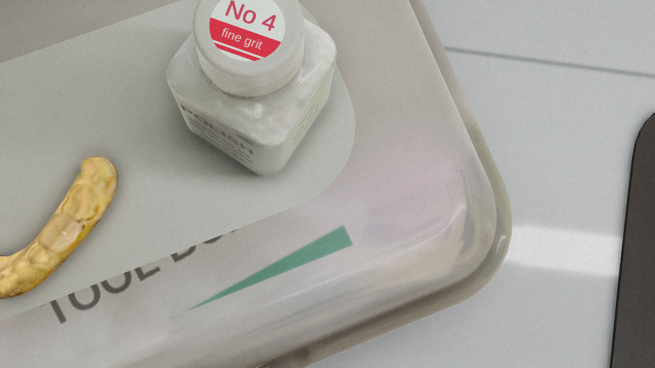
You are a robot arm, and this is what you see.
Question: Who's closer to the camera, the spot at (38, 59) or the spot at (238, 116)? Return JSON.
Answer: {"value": "spot at (238, 116)"}

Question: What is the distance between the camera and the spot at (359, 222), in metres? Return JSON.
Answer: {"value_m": 0.249}

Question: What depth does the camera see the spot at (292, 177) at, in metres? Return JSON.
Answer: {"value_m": 0.249}

